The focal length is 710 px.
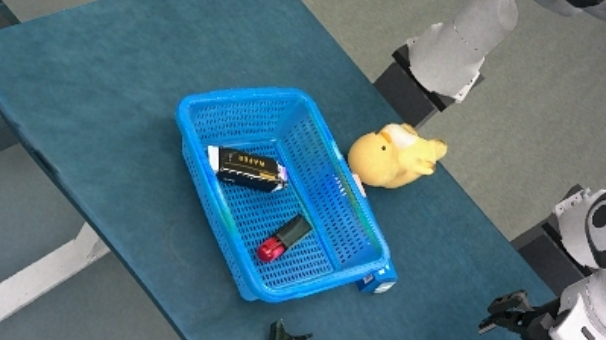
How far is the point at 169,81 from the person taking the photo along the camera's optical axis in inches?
47.95

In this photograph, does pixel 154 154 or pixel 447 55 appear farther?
pixel 447 55

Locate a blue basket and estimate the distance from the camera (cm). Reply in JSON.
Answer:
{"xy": [189, 108], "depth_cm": 107.1}

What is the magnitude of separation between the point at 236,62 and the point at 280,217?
0.33m

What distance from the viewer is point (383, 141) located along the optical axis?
4.088ft

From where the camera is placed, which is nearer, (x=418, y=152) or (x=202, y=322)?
(x=202, y=322)

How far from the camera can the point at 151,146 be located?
1126 mm

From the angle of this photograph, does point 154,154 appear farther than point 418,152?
No

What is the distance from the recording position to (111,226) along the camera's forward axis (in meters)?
1.02

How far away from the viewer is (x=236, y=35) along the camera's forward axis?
4.473 feet

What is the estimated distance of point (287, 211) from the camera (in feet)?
3.90

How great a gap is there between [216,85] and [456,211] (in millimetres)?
537

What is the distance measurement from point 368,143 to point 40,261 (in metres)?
0.88

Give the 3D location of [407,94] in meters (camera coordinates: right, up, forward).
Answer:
(0.236, 0.169, 1.592)

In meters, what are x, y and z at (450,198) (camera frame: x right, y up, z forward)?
(0.298, -0.057, 1.425)

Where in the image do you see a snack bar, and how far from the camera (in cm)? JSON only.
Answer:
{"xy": [249, 175], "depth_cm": 114.0}

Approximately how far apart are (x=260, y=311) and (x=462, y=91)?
79.6 cm

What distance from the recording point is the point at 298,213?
3.951 feet

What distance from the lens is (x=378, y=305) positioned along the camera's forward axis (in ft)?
3.88

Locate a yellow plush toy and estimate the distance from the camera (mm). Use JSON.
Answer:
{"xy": [377, 167], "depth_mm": 1238}
